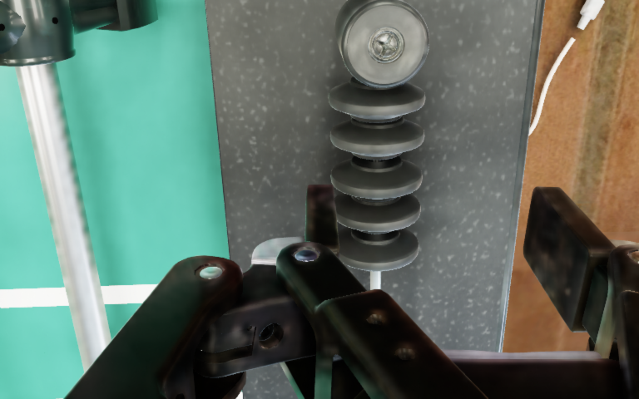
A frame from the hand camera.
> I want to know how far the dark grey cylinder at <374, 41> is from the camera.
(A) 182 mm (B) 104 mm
A
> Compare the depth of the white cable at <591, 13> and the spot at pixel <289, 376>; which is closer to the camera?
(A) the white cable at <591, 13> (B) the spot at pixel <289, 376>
B
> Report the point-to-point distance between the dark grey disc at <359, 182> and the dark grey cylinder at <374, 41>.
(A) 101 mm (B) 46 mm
B
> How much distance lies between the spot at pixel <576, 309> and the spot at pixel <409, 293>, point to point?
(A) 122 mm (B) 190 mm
A
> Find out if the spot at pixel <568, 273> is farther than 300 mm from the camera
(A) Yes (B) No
B
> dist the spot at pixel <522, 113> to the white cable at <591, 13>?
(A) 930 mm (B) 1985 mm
A
